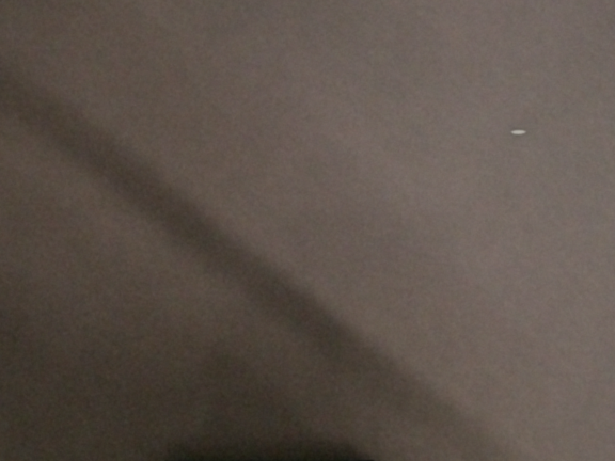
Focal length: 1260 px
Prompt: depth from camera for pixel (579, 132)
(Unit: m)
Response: 0.185 m

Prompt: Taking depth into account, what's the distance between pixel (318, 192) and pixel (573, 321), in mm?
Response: 43 mm

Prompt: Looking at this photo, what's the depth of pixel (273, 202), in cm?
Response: 18.8 cm

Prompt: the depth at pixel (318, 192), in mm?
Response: 187 mm

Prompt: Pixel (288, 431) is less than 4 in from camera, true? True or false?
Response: False

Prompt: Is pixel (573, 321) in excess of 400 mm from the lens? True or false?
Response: False

